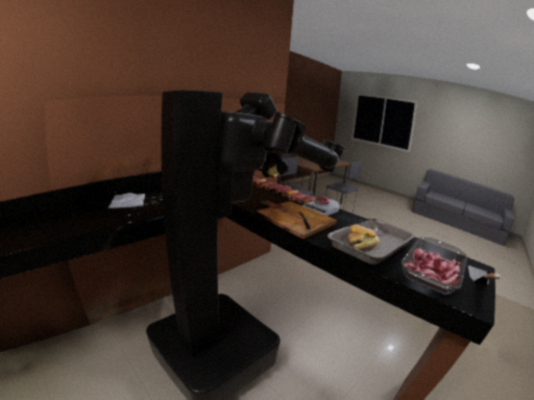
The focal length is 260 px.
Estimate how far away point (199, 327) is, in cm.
115.1
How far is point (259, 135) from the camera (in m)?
0.942
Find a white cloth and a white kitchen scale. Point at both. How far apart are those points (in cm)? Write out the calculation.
White cloth: pixel (117, 200), depth ≈ 138.7 cm
White kitchen scale: pixel (318, 208), depth ≈ 148.8 cm
Difference in the image plane ≈ 117.5 cm
Depth difference = 148.8 − 138.7 = 10.1 cm
Straight-line distance = √(difference in the image plane² + depth difference²) = √(117.5² + 10.1²) = 117.9 cm
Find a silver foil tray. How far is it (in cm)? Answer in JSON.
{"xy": [340, 239], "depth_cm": 117.7}
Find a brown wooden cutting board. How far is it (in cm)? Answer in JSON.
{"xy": [285, 219], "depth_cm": 131.9}
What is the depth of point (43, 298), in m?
1.238
